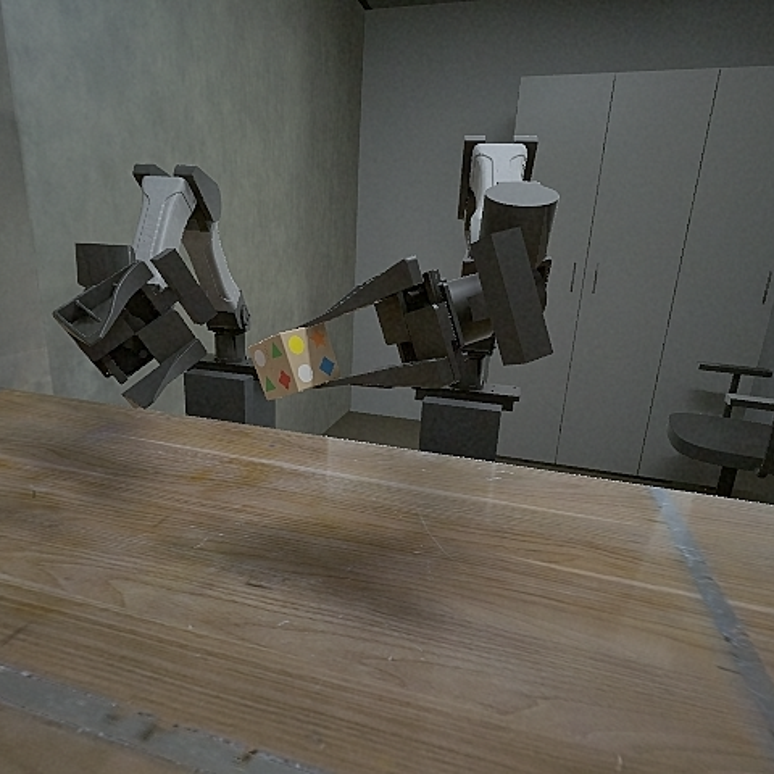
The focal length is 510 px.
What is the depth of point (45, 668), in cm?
32.8
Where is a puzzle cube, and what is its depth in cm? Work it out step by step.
Position in the image: (276, 362)
Endpoints: (258, 372), (332, 348)
Span in the image = sqrt((332 - 258)^2 + (372 - 348)^2) = 78 px
Actual span: about 6.7 cm
Depth = focal length * actual span / span in the image = 510 * 6.7 / 78 = 43.8 cm
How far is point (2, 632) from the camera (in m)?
0.356
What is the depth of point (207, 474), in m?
0.604
